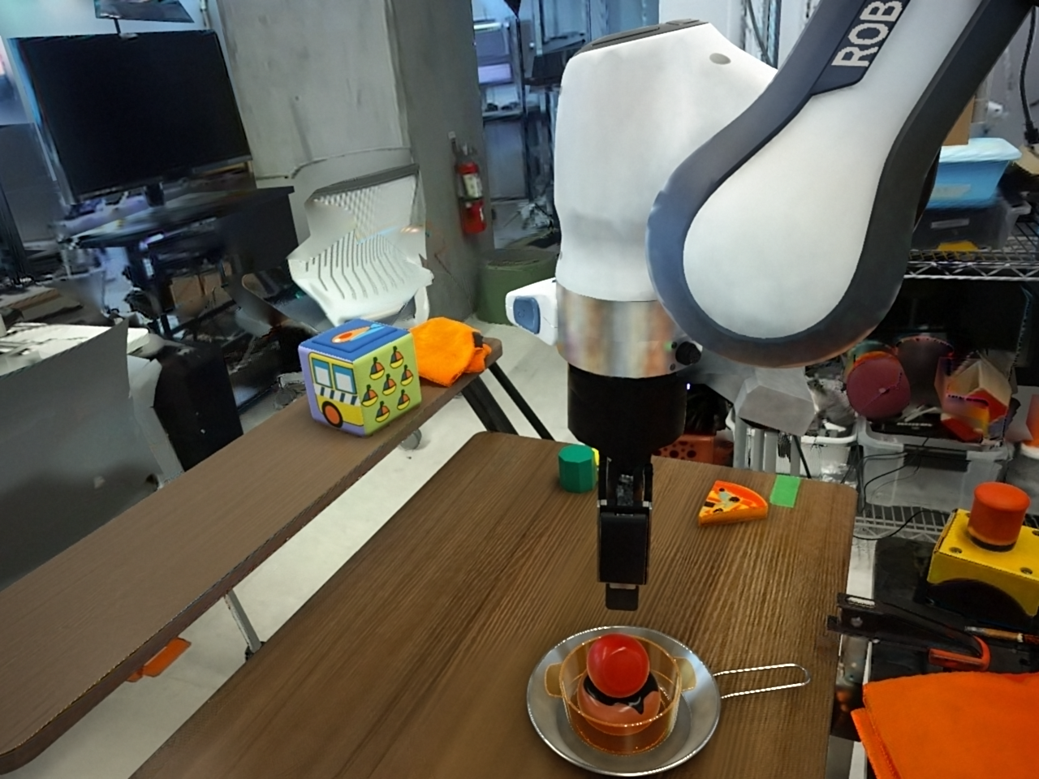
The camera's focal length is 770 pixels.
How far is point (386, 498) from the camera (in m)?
2.17
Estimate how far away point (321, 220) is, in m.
2.10
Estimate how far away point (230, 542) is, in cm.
58.0
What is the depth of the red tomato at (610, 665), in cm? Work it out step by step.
Physical size ≈ 4.2 cm
Opposite edges: (587, 665), (649, 665)
Size in pixels = 649 - 587 = 62 px
Distance = focal length × physical size / size in pixels = 770 × 4.2 / 62 = 52.2 cm
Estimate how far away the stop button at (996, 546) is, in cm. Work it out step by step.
Physical size ≈ 11.0 cm
Opposite edges: (973, 618), (1016, 487)
Size in pixels = √((1016 - 973)² + (618 - 487)²) = 138 px
Distance = focal length × physical size / size in pixels = 770 × 11.0 / 138 = 61.4 cm
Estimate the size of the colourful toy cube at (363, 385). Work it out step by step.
Physical size ≈ 11.4 cm
Opposite edges: (351, 320), (373, 433)
Size in pixels = √((373 - 351)² + (433 - 320)²) = 115 px
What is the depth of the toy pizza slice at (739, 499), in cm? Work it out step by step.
Physical size ≈ 6.0 cm
Opposite edges: (703, 505), (761, 497)
Size in pixels = √((761 - 703)² + (505 - 497)²) = 59 px
Distance = focal length × physical size / size in pixels = 770 × 6.0 / 59 = 78.3 cm
